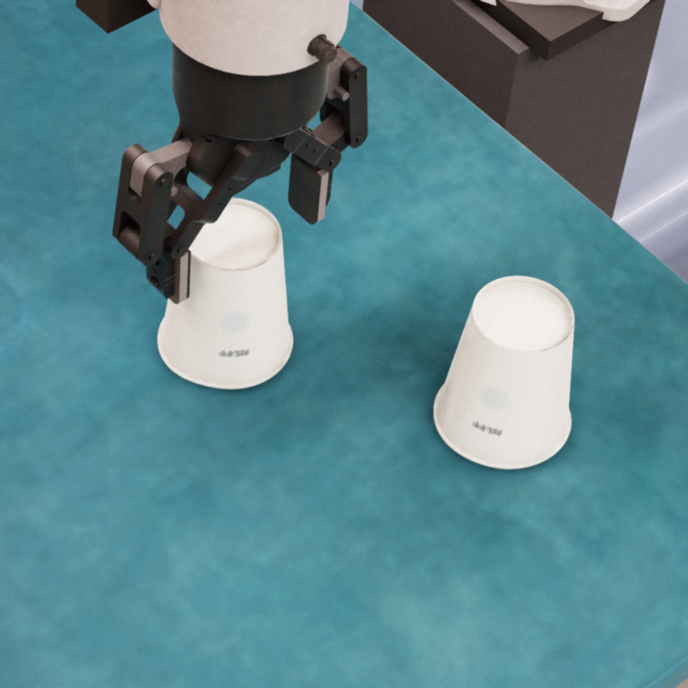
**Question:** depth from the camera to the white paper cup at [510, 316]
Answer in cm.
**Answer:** 113.9

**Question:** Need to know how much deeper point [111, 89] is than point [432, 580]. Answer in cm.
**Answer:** 21.5

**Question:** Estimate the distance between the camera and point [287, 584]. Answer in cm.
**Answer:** 111.8

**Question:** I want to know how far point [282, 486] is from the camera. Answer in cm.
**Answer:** 115.7

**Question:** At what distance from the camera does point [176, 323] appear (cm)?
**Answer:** 118.1

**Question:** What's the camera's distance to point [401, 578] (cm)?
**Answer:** 112.6

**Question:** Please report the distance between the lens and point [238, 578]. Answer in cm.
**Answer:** 111.8

